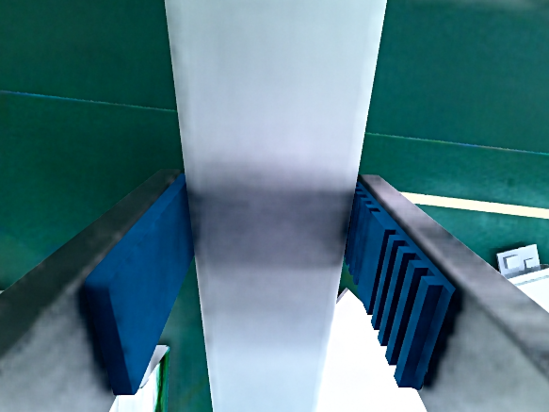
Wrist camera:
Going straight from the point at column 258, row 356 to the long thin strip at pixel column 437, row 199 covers 15 cm.
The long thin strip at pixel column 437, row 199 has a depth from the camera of 19 cm.
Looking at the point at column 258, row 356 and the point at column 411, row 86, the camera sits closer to the point at column 258, row 356.
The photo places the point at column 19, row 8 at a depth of 18 cm.
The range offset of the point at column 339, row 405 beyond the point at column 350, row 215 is 11 cm.
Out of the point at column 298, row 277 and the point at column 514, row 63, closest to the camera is the point at column 298, row 277.
